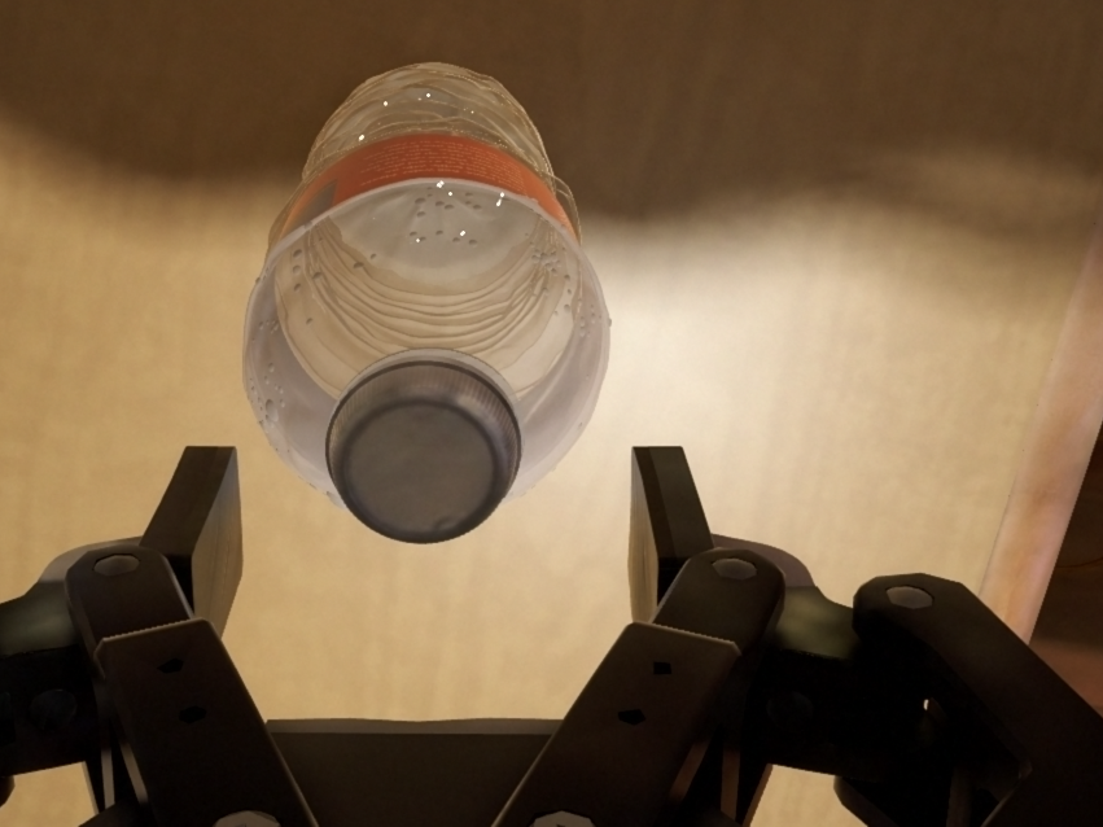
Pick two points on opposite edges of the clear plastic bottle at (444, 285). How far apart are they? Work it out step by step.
Actual span ≈ 6.0 cm
Edges: (254, 287), (599, 284)
Span in pixels = √((599 - 254)² + (287 - 284)²) = 345 px
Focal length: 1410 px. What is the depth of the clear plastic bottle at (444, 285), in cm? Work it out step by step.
Depth = focal length · actual span / span in pixels = 1410 · 6.0 / 345 = 24.5 cm
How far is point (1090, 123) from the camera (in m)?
0.40
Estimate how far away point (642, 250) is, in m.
0.41
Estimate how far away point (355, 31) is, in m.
0.39
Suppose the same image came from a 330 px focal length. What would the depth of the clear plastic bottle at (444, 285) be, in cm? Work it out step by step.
Depth = focal length · actual span / span in pixels = 330 · 6.0 / 345 = 5.7 cm
